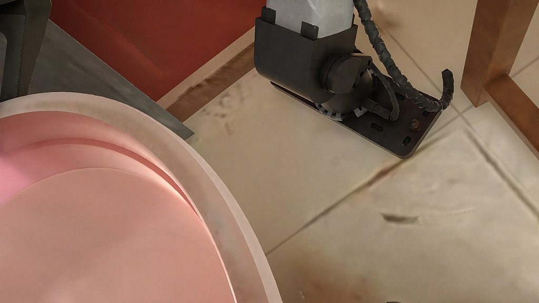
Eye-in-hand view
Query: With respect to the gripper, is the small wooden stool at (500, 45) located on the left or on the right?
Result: right
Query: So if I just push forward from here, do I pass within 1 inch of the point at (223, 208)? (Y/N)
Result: Y
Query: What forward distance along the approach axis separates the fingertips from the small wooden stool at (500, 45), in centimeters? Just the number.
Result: 25.5
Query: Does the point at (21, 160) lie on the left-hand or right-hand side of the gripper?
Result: left
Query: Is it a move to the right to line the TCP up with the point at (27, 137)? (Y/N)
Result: N
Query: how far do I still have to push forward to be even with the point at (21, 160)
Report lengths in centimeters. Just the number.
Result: 12.2
